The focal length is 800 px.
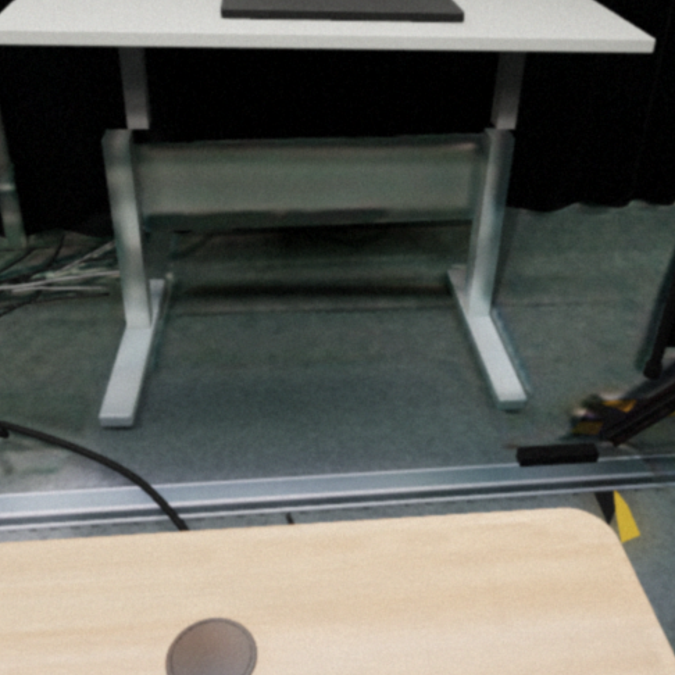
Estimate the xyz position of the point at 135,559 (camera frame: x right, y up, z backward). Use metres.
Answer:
(-0.119, -0.130, -0.492)

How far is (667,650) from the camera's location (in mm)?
446

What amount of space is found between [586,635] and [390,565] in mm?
117

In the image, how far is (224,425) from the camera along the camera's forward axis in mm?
1608

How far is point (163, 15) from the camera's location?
1341 millimetres

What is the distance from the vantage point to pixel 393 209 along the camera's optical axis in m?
1.749

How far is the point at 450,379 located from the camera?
1741 mm

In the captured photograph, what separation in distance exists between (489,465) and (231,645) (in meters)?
1.089

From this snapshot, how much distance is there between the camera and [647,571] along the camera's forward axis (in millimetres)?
1335

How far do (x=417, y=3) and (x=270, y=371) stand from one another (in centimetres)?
80.8

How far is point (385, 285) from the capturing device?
2.052 meters

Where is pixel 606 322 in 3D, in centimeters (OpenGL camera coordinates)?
(65.8, 3.8, -193.5)

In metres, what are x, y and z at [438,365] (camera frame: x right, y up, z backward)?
(0.226, -0.060, -1.780)

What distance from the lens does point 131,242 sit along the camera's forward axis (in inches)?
65.91

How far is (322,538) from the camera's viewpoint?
1.662 feet

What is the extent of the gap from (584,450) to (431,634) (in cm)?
110.9
